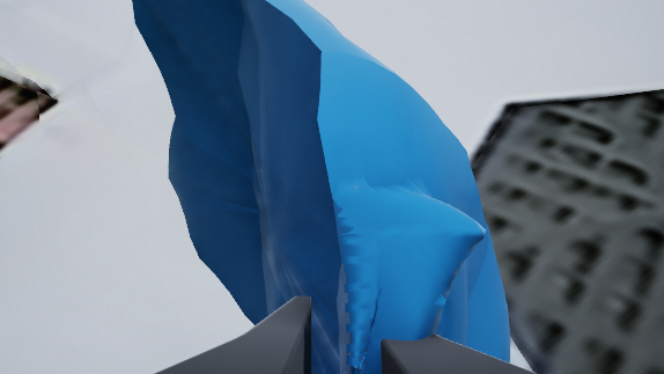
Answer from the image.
point (14, 295) z distance from camera	394 millimeters
nearer item, point (397, 198) vs point (59, 228)	point (397, 198)
farther object (point (369, 143) | point (27, 361))	point (27, 361)
greater camera distance (point (482, 125), point (4, 345))	point (482, 125)
point (14, 295)–point (369, 143) distance	368 millimeters
Euclidean point (482, 125)–point (59, 228)	301 millimeters
3D dist point (4, 345) to point (397, 198)	353 millimeters
